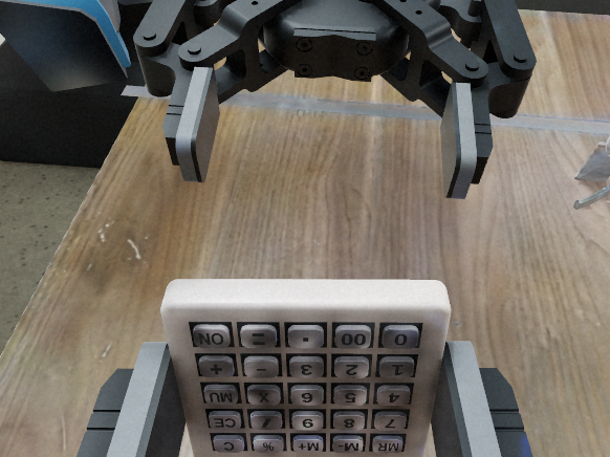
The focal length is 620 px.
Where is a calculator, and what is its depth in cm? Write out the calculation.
Position in the image: (293, 437)
Endpoints: (182, 404), (433, 404)
Apparent size = 433 - 182 = 251 px
Real size ~ 5.4 cm
Depth = focal length * real size / apparent size = 620 * 5.4 / 251 = 13.3 cm
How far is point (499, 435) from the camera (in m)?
0.11
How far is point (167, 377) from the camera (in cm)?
12.1
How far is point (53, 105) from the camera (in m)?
1.66
